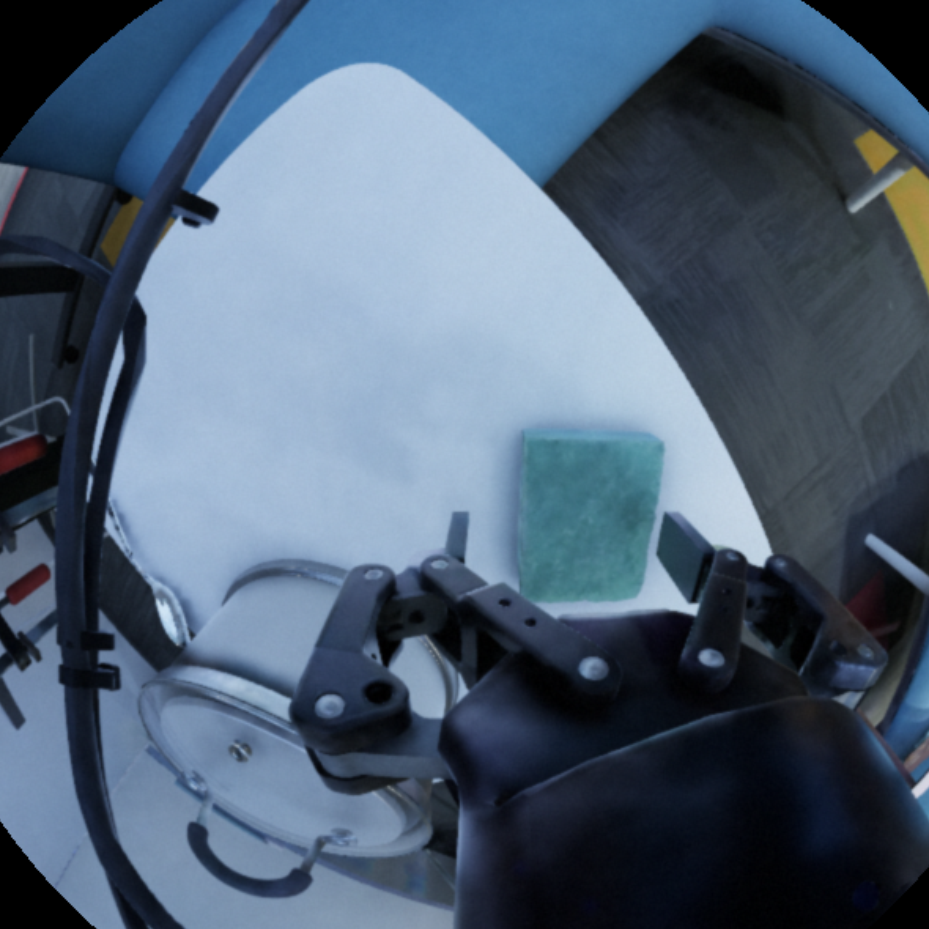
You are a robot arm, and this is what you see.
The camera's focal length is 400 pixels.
From the fingertips, how far forward (along the gripper axis) is the point at 496,118?
(A) 20.3 centimeters (B) 32.3 centimeters
A
How close are the fingertips to the silver spoon, distance-wise?
(A) 28.2 centimeters (B) 58.4 centimeters
A
Tell me whether the point at 310,273 is left or right of the end effector.
(A) right (B) left
B
The point at 285,137 is on the left or the right of the end effector?
(A) right (B) left
B
How much should the hand move in the plane at right angles to the fingers to point right at the point at 496,118?
(A) right: 2.6 centimeters and up: 29.6 centimeters (B) left: 2.6 centimeters and up: 29.6 centimeters (C) right: 2.6 centimeters and down: 29.6 centimeters (D) left: 2.6 centimeters and down: 29.6 centimeters
B
How far in front of the tool tip does the point at 285,137 sit along the gripper's pointing direction, ignoring sideways offset?
2.7 centimeters
Tell me the along-axis distance from the gripper's tips to the point at 310,273.
2.6 centimeters
